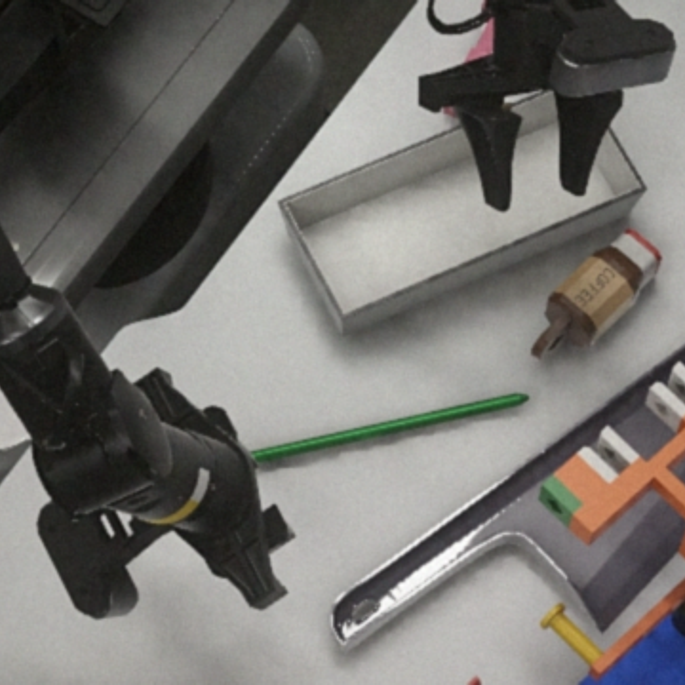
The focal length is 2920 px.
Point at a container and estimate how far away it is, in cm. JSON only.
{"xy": [583, 326], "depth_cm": 198.1}
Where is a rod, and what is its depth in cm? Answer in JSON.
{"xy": [370, 430], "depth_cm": 196.8}
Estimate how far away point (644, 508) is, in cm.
196.0
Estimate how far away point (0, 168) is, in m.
2.235
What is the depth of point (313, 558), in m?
1.940
